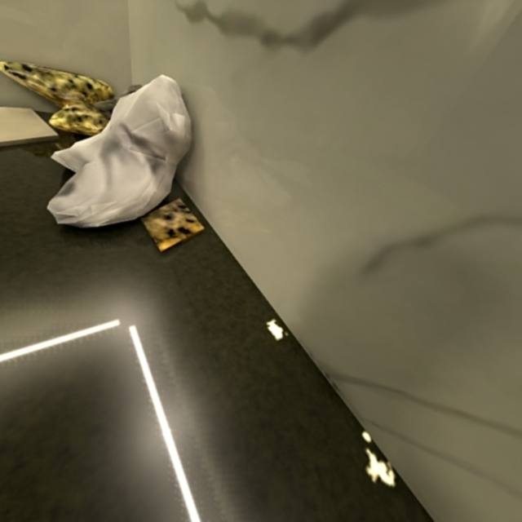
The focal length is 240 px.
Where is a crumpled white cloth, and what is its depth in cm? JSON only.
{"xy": [145, 151], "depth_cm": 26.2}
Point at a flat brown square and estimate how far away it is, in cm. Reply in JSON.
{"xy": [170, 226], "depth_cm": 26.1}
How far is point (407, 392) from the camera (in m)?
0.134
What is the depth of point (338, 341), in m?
0.166
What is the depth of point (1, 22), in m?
0.321
